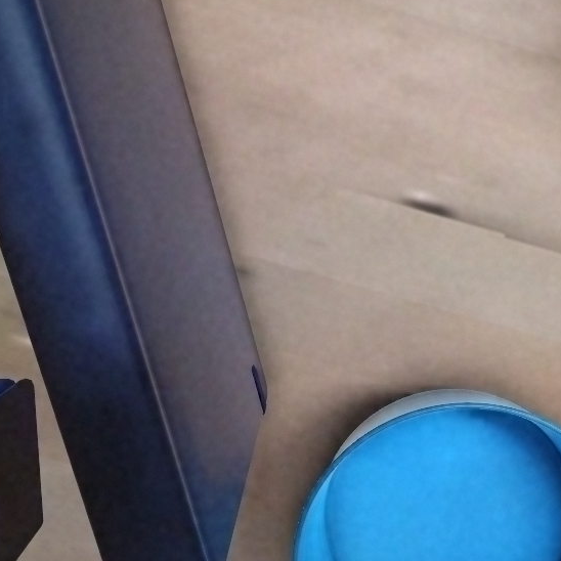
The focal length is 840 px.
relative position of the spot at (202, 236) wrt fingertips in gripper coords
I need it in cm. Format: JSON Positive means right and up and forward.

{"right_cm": -5.1, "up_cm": 0.2, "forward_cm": 16.8}

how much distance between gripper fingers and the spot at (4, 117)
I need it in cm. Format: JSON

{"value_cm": 10.4}

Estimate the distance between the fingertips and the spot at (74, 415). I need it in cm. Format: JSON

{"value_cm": 9.3}

